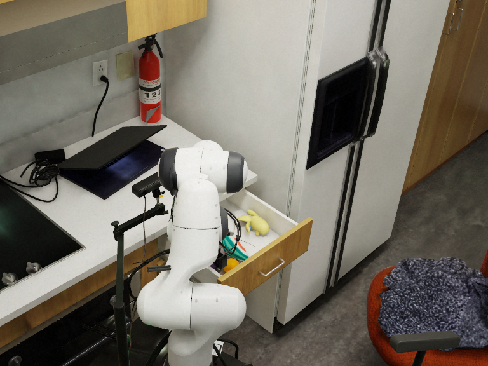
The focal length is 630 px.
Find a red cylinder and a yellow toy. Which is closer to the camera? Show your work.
Red cylinder: at (147, 107), depth ≈ 256.0 cm
Yellow toy: at (261, 225), depth ≈ 231.3 cm
Depths: 231.3 < 256.0
Closer to the camera: yellow toy
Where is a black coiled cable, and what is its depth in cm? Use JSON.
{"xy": [49, 174], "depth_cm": 221.7}
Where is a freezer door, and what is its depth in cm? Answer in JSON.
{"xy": [339, 42], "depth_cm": 207.3}
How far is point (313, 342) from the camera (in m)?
2.86
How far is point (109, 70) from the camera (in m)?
2.44
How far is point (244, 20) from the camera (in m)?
2.19
